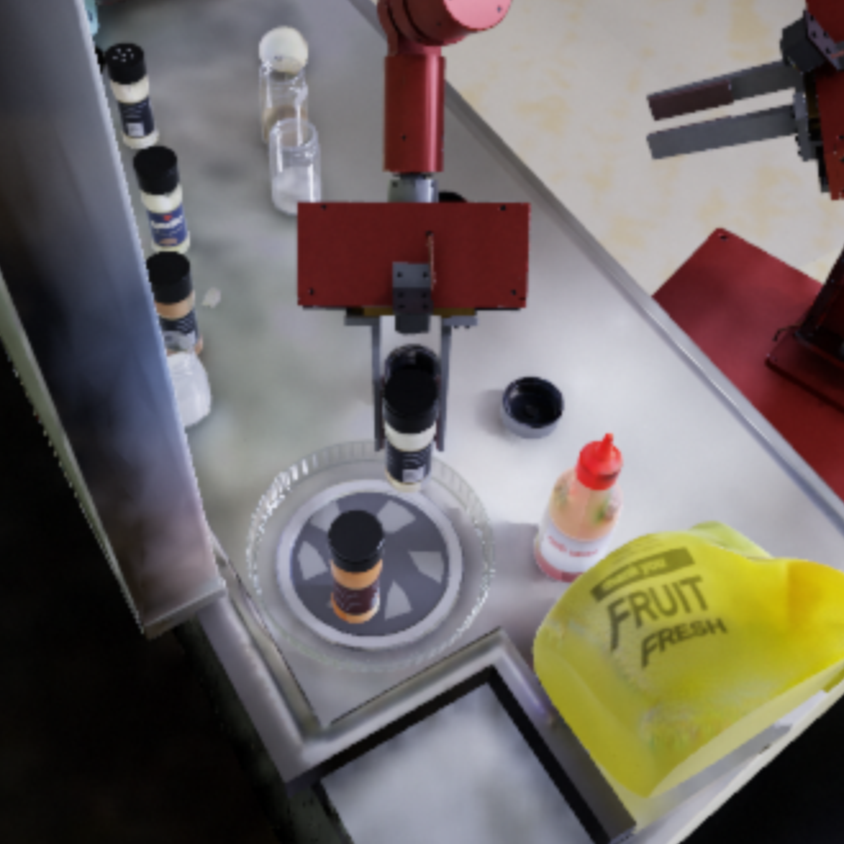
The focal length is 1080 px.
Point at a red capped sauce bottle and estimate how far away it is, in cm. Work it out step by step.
Position in the image: (591, 527)
Endpoints: (541, 515), (611, 538)
Apparent size = sqrt((611 - 541)**2 + (538 - 515)**2) = 74 px
Actual size ~ 5.6 cm
Distance = focal length * actual size / apparent size = 1080 * 5.6 / 74 = 81.7 cm
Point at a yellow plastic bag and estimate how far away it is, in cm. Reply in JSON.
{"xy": [699, 678], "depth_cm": 64.4}
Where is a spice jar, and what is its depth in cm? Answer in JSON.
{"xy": [416, 447], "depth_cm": 79.0}
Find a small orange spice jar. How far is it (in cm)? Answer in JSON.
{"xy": [357, 604], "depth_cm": 82.8}
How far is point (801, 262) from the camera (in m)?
2.099
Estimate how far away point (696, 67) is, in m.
2.430
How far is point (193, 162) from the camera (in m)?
1.168
